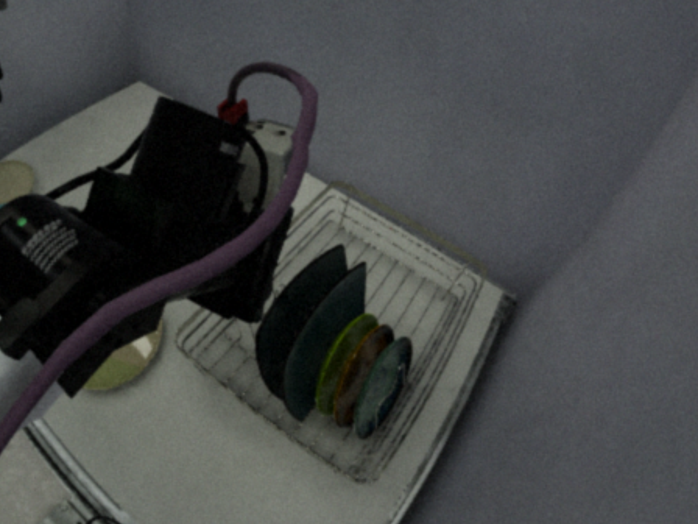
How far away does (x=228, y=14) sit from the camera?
68.4 cm

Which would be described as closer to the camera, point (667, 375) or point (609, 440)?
point (667, 375)

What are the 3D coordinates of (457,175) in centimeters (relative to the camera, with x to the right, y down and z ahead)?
(19.2, -14.8, 68.0)

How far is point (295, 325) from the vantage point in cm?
51.1

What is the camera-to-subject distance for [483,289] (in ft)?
2.518

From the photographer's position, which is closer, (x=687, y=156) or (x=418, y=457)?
(x=687, y=156)

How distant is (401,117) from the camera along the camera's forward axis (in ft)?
2.170

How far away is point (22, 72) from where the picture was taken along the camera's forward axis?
664 millimetres

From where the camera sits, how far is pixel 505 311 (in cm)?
77.4

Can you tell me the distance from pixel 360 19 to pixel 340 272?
0.405 m

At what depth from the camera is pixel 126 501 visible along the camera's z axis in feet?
1.385

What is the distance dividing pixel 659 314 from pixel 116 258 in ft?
1.298

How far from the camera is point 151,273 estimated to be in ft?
0.534

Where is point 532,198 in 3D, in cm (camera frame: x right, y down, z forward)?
(31.1, -10.0, 62.9)

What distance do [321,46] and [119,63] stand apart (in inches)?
27.14

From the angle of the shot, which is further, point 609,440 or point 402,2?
point 402,2

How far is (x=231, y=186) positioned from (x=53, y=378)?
13.9cm
